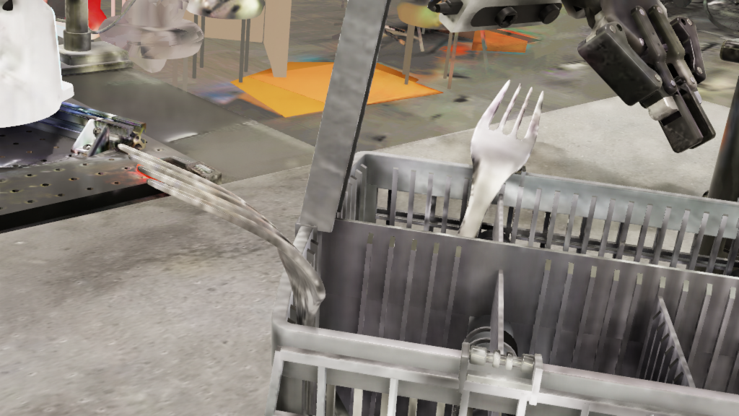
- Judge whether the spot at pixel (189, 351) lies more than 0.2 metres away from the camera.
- yep
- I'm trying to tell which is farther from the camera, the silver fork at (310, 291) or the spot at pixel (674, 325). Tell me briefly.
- Probably the spot at pixel (674, 325).
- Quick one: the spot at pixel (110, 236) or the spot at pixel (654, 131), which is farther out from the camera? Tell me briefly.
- The spot at pixel (654, 131) is farther.
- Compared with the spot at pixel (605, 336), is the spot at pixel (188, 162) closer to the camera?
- nope
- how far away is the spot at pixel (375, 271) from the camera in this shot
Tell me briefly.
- Looks like 0.291 metres.
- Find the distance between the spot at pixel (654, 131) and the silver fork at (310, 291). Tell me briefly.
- Around 0.742 metres, point to point.
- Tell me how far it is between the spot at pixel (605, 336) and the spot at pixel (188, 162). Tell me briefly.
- Roughly 0.514 metres.
